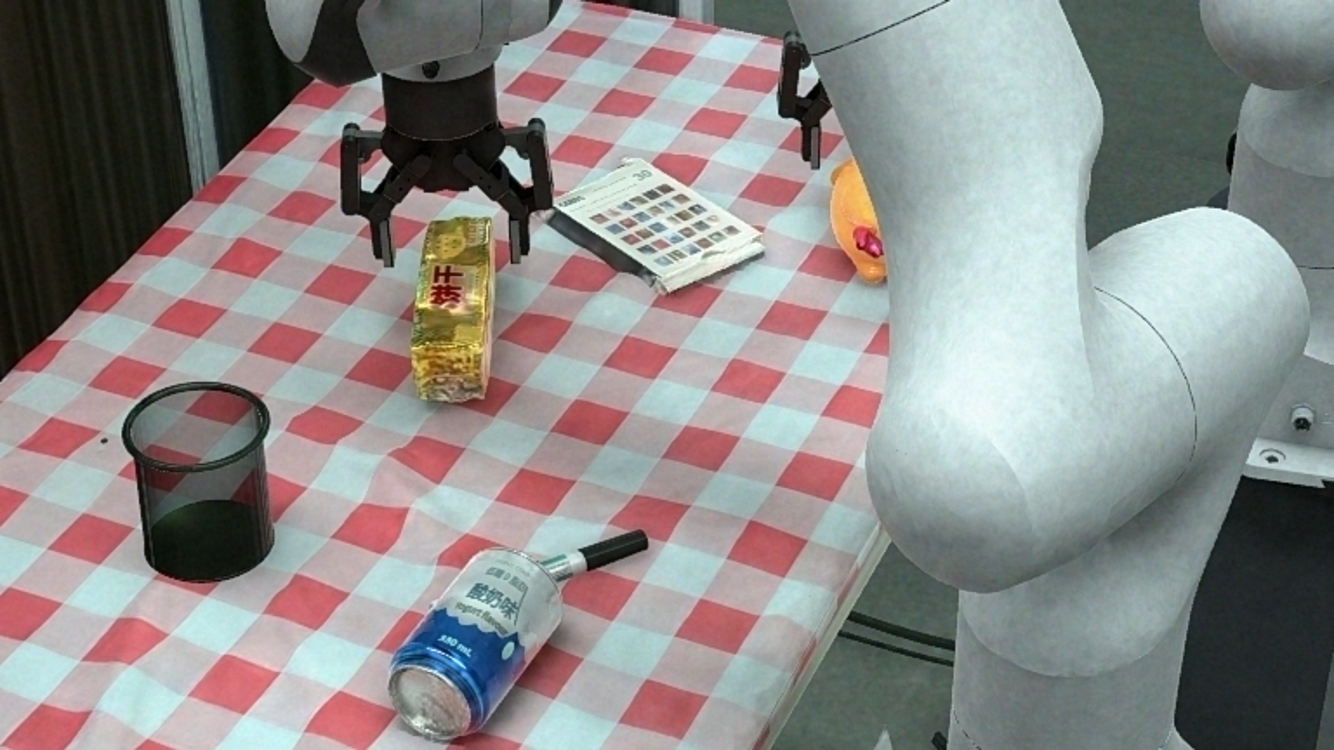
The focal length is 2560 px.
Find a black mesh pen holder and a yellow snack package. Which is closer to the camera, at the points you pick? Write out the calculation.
Black mesh pen holder: pixel (214, 455), depth: about 163.8 cm
Yellow snack package: pixel (466, 247), depth: about 182.0 cm
Comparison: 163.8 < 182.0
Closer: black mesh pen holder
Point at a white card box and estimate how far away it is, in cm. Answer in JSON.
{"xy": [645, 209], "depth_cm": 192.7}
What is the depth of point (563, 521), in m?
1.633
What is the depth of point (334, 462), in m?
1.687
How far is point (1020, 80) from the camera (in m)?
1.096
